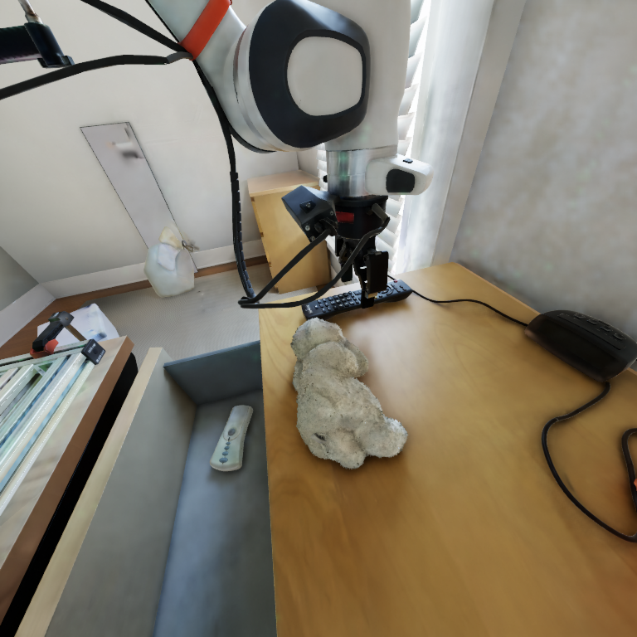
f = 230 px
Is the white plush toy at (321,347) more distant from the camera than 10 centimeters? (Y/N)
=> Y
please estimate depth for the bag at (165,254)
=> 184.0 centimeters
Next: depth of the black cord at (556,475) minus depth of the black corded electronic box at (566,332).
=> -10.8 centimeters
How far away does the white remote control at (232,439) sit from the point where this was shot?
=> 46.8 centimeters
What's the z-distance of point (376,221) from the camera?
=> 30.5 centimeters
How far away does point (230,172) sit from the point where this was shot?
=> 29.6 centimeters
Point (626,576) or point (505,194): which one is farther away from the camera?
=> point (505,194)
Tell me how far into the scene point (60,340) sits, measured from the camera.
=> 131.1 centimeters
